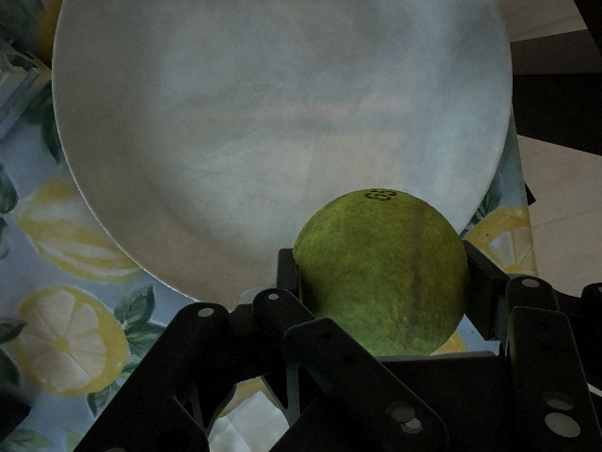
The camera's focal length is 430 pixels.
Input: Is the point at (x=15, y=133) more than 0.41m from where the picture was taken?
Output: no
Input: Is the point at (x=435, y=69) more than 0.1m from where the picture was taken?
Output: yes
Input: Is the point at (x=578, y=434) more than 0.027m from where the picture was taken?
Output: yes
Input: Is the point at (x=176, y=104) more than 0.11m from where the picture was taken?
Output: yes
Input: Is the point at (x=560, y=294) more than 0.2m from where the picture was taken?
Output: no
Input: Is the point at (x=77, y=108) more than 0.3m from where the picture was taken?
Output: no
